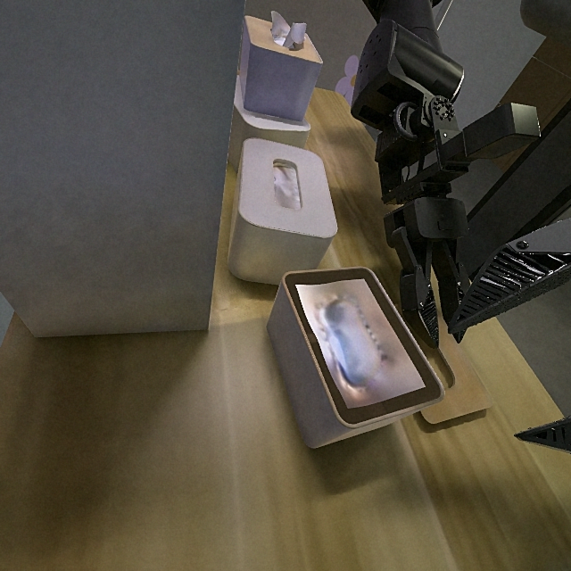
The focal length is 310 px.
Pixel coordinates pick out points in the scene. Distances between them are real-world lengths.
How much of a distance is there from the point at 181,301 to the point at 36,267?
0.337 ft

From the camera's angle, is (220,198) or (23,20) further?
(220,198)

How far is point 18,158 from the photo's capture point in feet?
0.500

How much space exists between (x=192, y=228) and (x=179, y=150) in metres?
0.056

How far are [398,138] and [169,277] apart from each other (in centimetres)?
31.2

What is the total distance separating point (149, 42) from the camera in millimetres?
126

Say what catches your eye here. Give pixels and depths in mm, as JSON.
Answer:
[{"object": "white tissue", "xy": [279, 24], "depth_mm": 467}, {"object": "cream tissue box", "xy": [260, 260], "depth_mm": 346}]

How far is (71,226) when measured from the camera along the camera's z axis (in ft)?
0.622

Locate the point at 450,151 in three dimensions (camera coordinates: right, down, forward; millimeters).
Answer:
(171, -139, 323)

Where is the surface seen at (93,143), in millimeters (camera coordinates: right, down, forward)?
(-95, -70, 153)

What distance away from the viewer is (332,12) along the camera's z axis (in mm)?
786

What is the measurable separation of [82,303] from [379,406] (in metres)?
0.286

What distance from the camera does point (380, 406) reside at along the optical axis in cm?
31.4

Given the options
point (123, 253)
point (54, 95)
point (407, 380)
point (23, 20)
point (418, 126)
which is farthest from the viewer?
point (418, 126)

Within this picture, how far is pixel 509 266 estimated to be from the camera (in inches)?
6.50

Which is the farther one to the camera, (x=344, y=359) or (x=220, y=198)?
(x=344, y=359)

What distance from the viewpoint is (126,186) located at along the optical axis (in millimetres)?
175

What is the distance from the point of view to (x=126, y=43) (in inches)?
4.92
